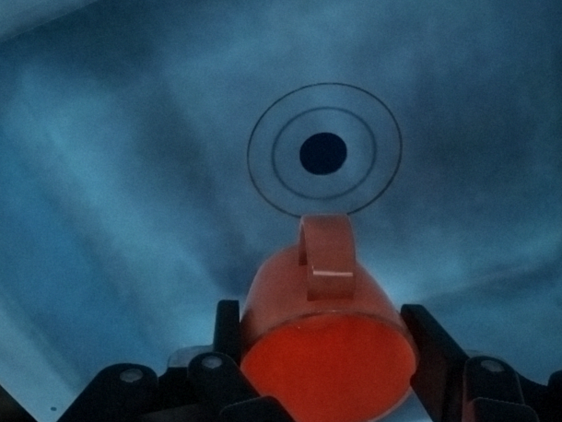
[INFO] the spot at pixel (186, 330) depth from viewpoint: 23.5 cm
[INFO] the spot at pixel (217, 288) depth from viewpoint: 22.3 cm
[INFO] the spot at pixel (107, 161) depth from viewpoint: 18.5 cm
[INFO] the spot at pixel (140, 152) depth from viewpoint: 18.4 cm
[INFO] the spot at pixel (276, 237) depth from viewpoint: 21.0 cm
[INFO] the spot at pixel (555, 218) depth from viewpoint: 21.0 cm
